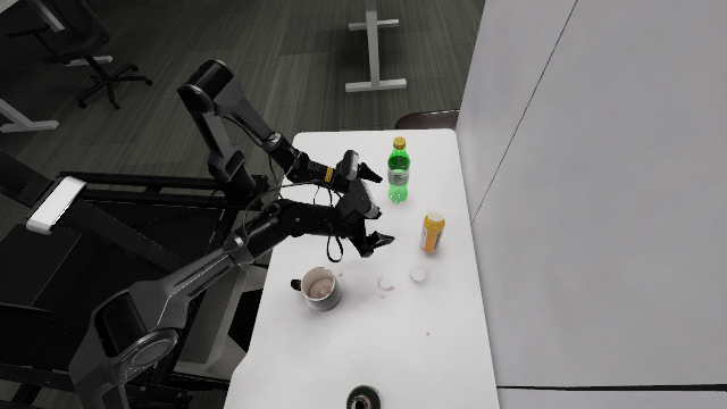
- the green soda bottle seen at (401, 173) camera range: 764 millimeters
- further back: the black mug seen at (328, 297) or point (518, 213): The black mug seen at (328, 297)
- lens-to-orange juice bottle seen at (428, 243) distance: 753 millimeters
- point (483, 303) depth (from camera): 730 millimeters
